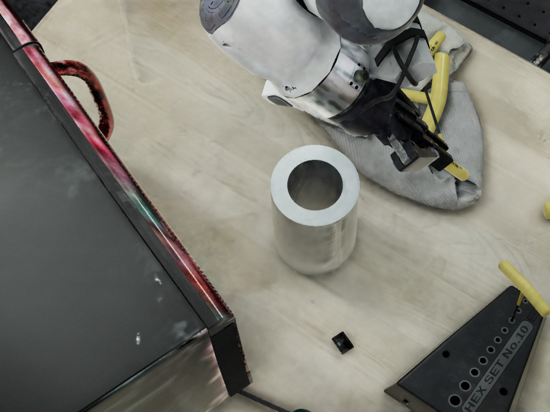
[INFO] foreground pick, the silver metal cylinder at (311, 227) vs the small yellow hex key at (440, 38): the silver metal cylinder
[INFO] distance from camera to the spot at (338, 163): 151 centimetres
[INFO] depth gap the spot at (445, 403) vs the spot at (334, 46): 20 centimetres
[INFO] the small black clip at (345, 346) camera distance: 158 centimetres
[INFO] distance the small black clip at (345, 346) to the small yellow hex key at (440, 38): 42 centimetres
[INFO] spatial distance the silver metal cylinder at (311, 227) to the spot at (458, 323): 24 centimetres
